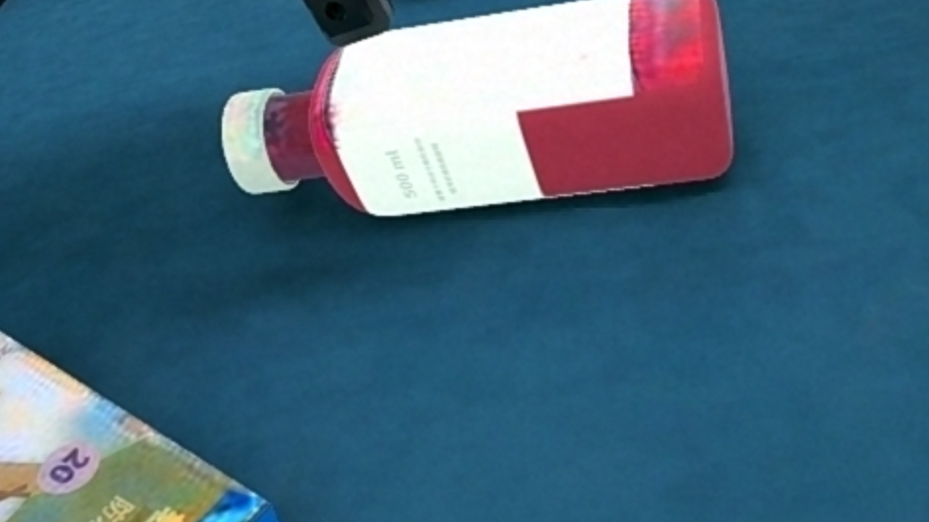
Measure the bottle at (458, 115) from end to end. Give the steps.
True size ≈ 17.3 cm
Endpoints: (265, 143), (726, 77)
Size in the image = √((726 - 265)² + (143 - 77)²) = 466 px
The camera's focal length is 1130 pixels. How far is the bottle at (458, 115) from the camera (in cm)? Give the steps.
Depth = focal length × true size / size in the image = 1130 × 17.3 / 466 = 42.0 cm
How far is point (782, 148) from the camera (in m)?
0.416
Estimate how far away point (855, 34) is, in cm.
46.1
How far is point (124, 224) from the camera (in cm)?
47.0
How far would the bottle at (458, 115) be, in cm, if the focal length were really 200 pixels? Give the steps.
Depth = focal length × true size / size in the image = 200 × 17.3 / 466 = 7.4 cm
